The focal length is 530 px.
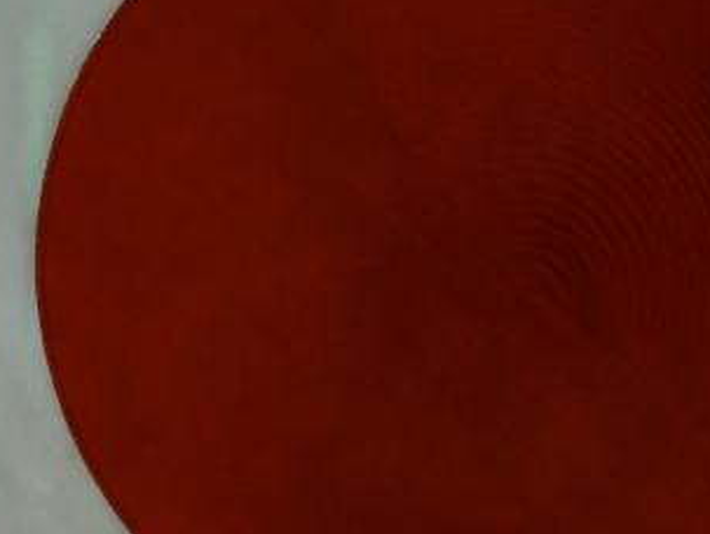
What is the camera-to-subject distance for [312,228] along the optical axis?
0.557 feet

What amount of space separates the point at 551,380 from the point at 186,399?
0.421ft

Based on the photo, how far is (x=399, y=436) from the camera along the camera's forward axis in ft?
0.557

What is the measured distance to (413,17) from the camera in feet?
0.532

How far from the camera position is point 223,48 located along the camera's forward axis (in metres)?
0.171

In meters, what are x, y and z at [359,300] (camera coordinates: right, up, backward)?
(0.002, -0.011, -0.169)

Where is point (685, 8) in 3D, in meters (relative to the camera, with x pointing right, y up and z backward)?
(0.112, 0.100, -0.148)

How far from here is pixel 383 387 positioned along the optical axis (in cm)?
16.9

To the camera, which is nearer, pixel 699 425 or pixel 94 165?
pixel 699 425

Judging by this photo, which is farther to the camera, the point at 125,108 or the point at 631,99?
the point at 125,108

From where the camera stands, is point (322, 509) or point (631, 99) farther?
point (322, 509)

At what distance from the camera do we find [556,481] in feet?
0.535

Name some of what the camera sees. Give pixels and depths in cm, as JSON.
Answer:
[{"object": "red placemat", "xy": [284, 317], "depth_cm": 17.3}]

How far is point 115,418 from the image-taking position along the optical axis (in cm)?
18.4

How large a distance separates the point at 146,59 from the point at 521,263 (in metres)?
0.150

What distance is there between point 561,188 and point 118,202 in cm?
15.2

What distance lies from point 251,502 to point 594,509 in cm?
12.8

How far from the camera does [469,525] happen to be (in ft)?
0.552
